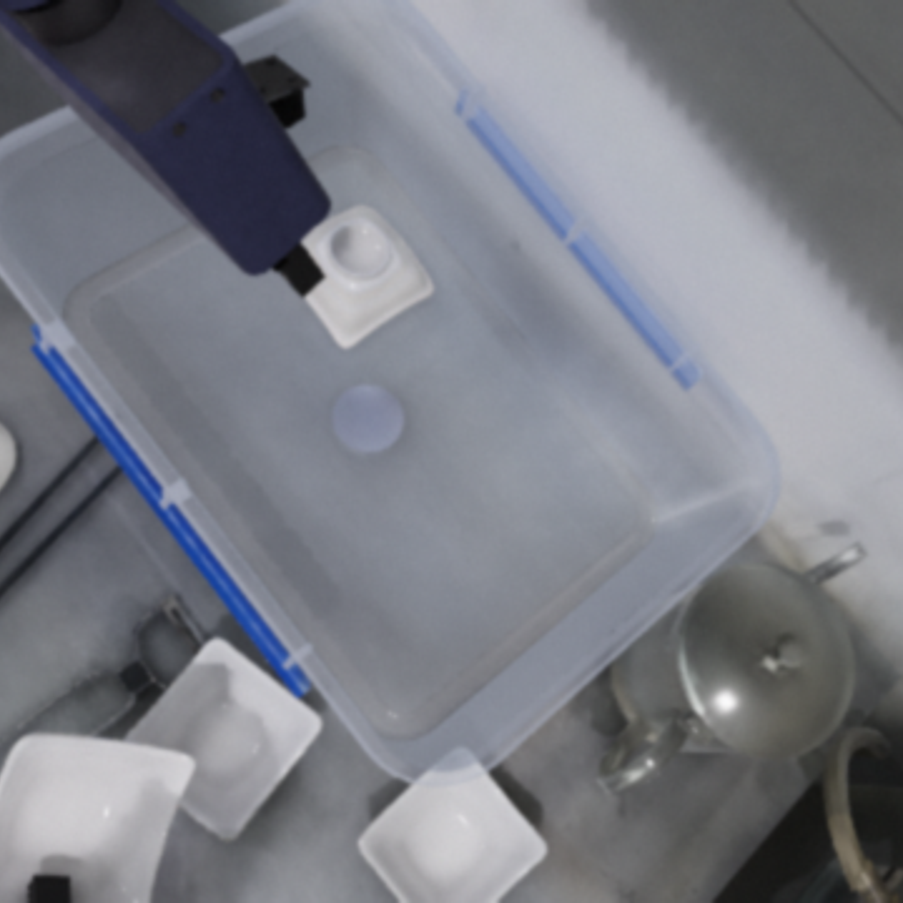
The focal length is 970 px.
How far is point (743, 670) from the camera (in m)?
0.52
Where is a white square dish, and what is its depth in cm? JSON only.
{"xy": [46, 826], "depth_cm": 45.7}
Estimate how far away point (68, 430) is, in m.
0.61
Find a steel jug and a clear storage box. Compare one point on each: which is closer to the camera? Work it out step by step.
Steel jug: pixel (681, 683), depth ≈ 53.5 cm
Clear storage box: pixel (412, 475), depth ≈ 65.1 cm
Compare the depths: 53.5 < 65.1
Closer to the camera: steel jug
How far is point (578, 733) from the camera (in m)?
0.63
